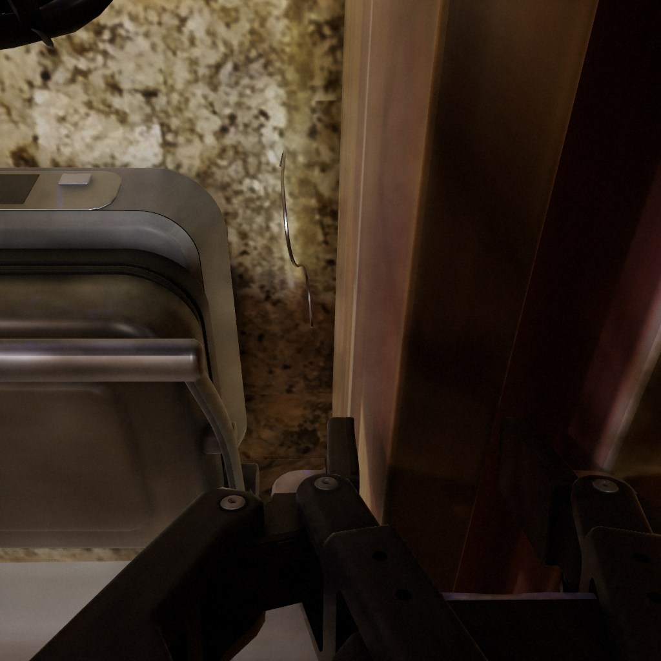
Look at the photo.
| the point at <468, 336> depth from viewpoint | 4.5 inches |
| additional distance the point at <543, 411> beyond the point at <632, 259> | 2.0 inches |
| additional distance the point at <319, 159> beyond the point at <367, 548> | 13.1 inches |
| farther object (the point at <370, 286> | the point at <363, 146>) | the point at <363, 146> |
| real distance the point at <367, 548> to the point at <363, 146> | 6.3 inches |
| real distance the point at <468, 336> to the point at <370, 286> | 2.9 inches |
